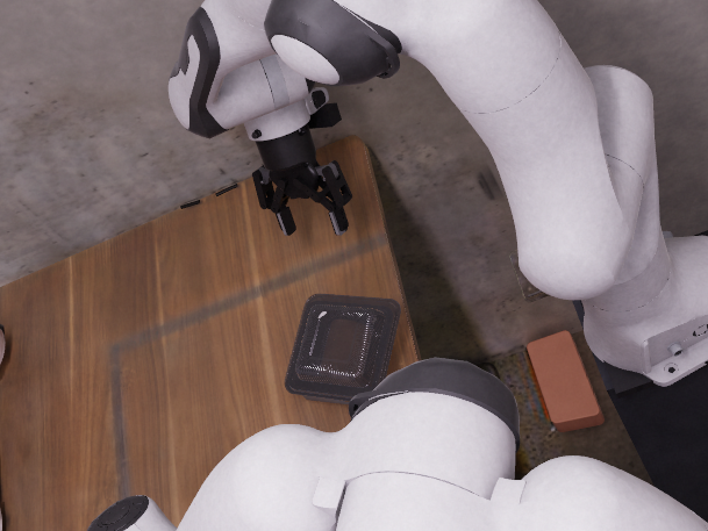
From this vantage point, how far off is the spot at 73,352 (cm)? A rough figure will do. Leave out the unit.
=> 166
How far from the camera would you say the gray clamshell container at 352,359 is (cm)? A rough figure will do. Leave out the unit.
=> 135
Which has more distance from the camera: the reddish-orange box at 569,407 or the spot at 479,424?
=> reddish-orange box at 569,407
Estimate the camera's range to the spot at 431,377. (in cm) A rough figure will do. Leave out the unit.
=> 69
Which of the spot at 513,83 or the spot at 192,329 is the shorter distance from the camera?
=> spot at 513,83
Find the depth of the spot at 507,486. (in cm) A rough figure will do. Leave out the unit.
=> 65
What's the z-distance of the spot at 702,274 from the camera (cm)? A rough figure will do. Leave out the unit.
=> 120
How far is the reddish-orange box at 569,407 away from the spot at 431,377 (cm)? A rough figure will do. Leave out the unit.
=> 153
